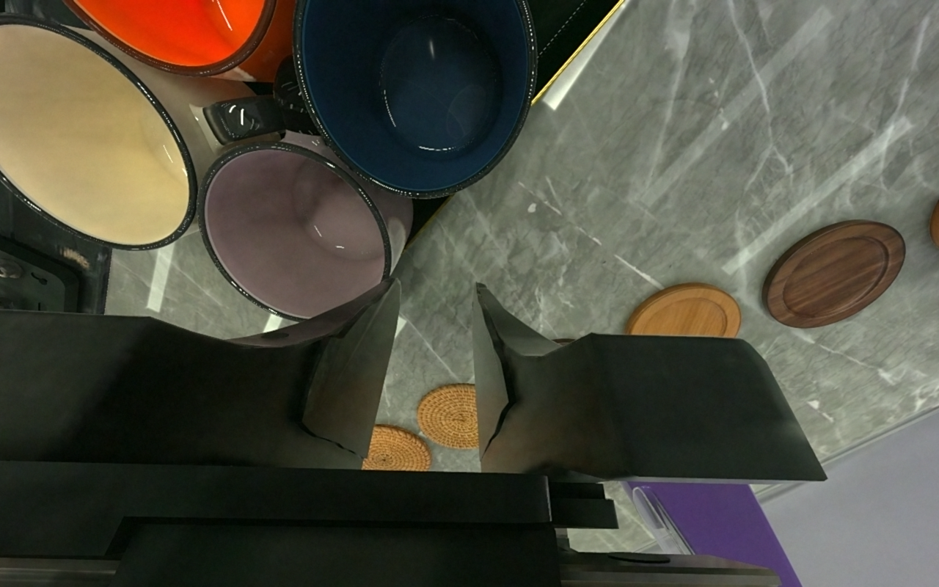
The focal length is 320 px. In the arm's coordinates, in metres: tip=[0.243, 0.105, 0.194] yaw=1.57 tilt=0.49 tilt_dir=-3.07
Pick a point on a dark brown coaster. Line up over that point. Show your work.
Dark brown coaster: pixel (843, 287)
Spot straight below the gripper: (454, 210)
Offset right in the picture ≈ 0.308 m
Offset up in the picture ≈ -0.038 m
Picture right, in the arm's axes = (cos(yaw), sin(yaw)) = (cos(1.57), sin(1.57)) = (0.001, 1.000)
Picture up, in the arm's axes = (-sin(yaw), cos(yaw)) = (-1.000, 0.001)
Move = offset right × picture right + offset up × picture up = 0.308 × (0.001, 1.000) + (-0.038) × (-1.000, 0.001) = (0.038, 0.308) m
Target = tip + move = (0.243, 0.105) + (0.038, 0.308) = (0.281, 0.413) m
Length of the move = √(0.038² + 0.308²) = 0.310 m
Lined up already (within 0.02 m)? 0.310 ≥ 0.02, so no
